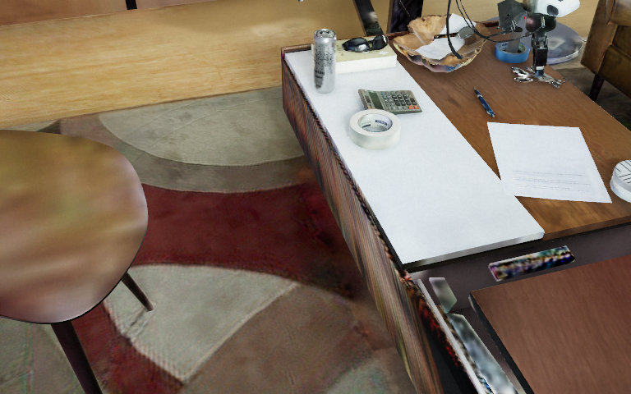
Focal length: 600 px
Given 0.7 m, is the wooden bowl at x=425, y=26 nearer the camera than that? (yes/no)
=> no
Can you estimate how far the white board at x=414, y=180 is from the silver can at x=325, y=83?
=> 0.40 m
Which is closer to where the photo was taken from, the silver can at x=325, y=83 or the paper sheet at x=533, y=173?
=> the paper sheet
What is the depth value of the surface at x=550, y=25?
=> 1.47 m
